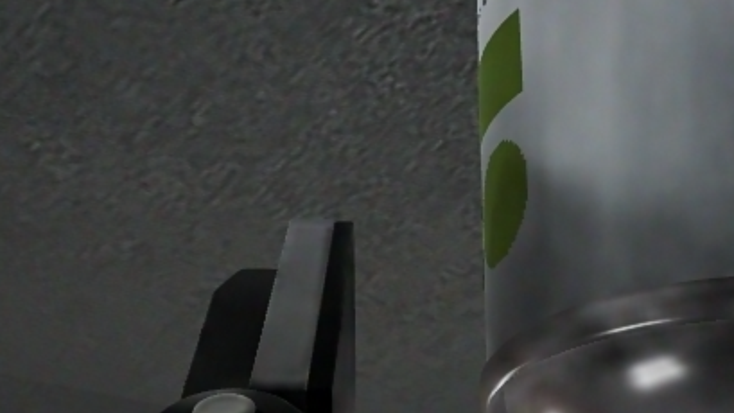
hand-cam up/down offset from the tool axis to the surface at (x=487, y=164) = up: 0.003 m
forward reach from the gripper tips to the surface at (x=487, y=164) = 0.019 m
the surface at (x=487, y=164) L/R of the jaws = left
